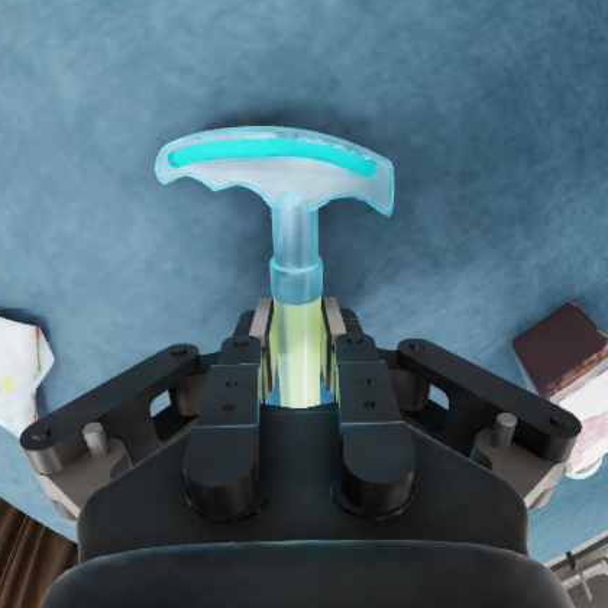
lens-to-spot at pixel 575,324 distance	16.7 cm
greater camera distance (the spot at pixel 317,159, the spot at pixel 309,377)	the spot at pixel 309,377
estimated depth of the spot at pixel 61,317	18.1 cm
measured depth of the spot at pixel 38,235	15.4 cm
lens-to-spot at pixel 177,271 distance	16.7 cm
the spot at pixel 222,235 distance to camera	15.8 cm
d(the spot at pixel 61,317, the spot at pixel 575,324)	27.6 cm
